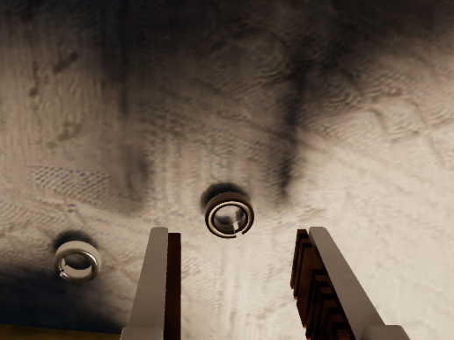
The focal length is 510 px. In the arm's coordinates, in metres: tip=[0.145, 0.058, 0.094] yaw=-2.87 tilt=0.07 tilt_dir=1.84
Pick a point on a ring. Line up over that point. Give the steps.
Ring: pixel (221, 201)
Going straight down, the gripper lands at: (230, 210)
Offset right in the image ≈ -0.003 m
Offset up in the image ≈ 0.006 m
Image right, in the arm's axes = (cos(yaw), sin(yaw)) = (cos(-2.87), sin(-2.87)) = (-0.963, -0.268)
Image up, in the arm's axes = (-sin(yaw), cos(yaw)) = (0.268, -0.963)
Move = offset right · image right + offset up · image up = -0.003 · (-0.963, -0.268) + 0.006 · (0.268, -0.963) = (0.004, -0.005) m
New position = tip + move = (0.145, 0.058) + (0.004, -0.005) = (0.149, 0.053) m
Distance to move = √(0.004² + (-0.005)²) = 0.006 m
Lined up already (within 0.02 m)? 0.006 < 0.02, so yes
